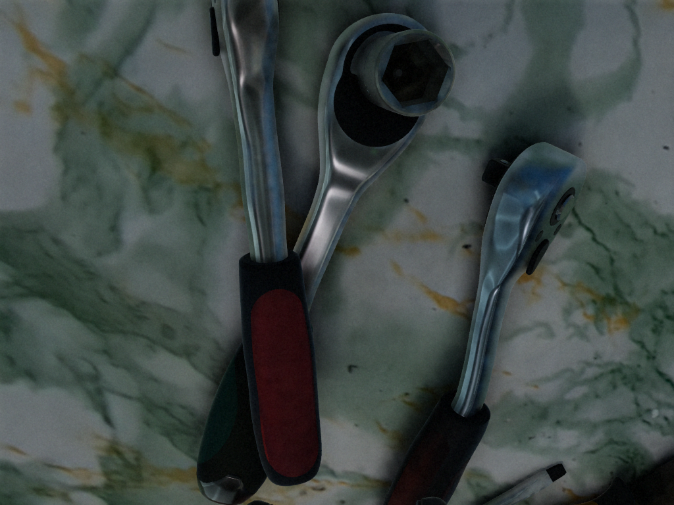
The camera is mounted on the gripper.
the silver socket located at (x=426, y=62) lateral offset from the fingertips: Right 1.9 cm.
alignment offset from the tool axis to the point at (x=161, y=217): Left 4.9 cm, then up 0.9 cm.
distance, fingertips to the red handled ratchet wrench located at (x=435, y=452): 9.6 cm.
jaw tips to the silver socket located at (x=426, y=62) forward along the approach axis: 7.4 cm.
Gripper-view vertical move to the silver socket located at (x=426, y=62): Up.
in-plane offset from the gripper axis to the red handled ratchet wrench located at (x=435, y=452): Right 3.0 cm, then down 5.9 cm.
